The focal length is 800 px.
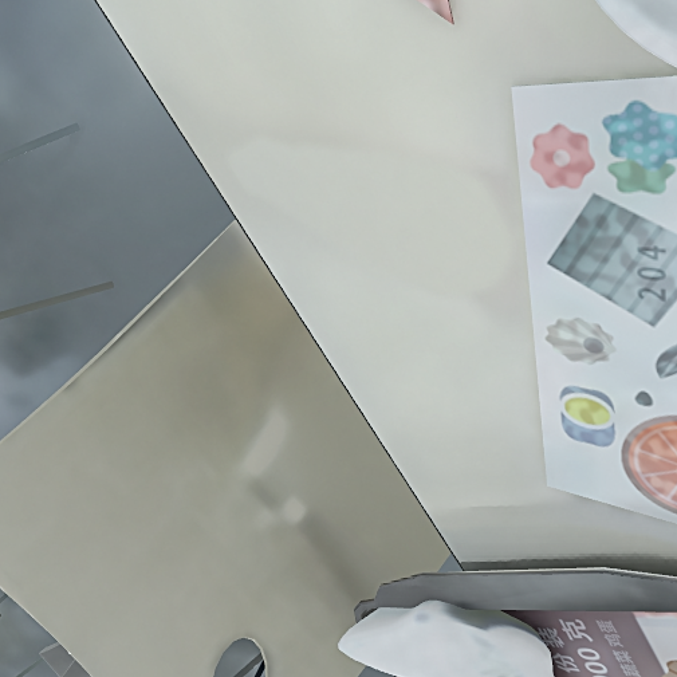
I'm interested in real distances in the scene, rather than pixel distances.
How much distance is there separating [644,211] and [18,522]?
0.522 meters

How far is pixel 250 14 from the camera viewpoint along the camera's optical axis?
1.121ft

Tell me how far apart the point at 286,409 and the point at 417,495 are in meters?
0.332

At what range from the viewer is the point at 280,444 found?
76.4cm

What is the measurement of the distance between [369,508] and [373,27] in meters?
0.551

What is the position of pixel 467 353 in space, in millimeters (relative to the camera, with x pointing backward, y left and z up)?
(-386, -61, -7)

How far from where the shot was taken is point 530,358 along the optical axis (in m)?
0.369

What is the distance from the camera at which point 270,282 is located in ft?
2.705

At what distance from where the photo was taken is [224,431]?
0.735 meters

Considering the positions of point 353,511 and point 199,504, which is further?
point 353,511

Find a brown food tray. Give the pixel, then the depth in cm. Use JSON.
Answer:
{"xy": [519, 595], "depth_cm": 43.2}

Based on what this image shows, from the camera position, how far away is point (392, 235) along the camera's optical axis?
0.369 meters

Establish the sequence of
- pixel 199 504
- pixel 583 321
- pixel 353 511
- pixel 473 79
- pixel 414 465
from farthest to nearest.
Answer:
pixel 353 511 → pixel 199 504 → pixel 414 465 → pixel 583 321 → pixel 473 79

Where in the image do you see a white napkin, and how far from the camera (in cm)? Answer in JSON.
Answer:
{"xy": [500, 657], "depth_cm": 45.8}

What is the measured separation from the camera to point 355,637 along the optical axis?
0.504 metres

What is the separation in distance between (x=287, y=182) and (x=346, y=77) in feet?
0.218

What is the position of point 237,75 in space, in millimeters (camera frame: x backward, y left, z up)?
(-363, 46, 121)

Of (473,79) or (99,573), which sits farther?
(99,573)

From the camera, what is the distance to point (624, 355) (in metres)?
0.340
